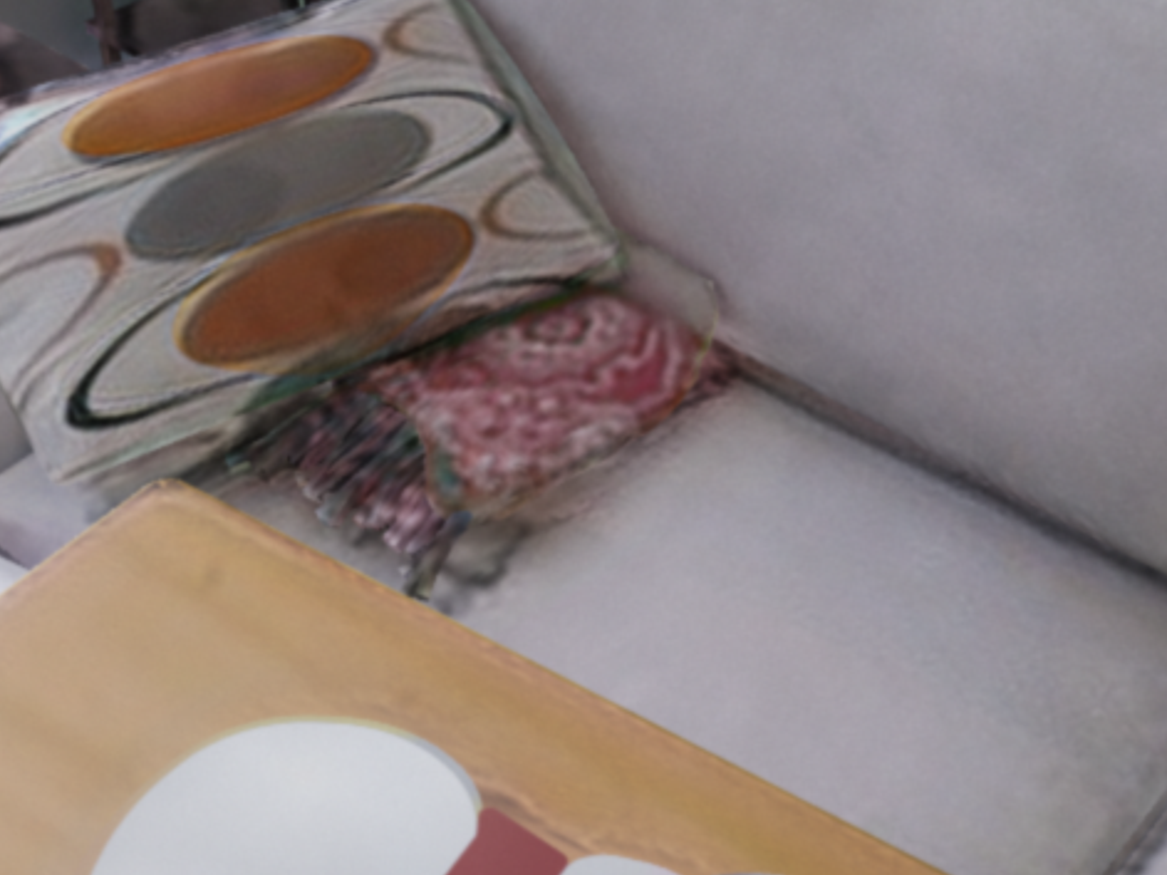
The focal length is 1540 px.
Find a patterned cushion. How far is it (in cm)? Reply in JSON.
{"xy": [372, 147], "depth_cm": 114.0}
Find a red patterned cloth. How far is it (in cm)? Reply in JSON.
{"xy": [603, 340], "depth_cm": 121.7}
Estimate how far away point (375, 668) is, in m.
0.308
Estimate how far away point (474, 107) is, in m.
1.196
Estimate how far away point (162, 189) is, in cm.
107.9
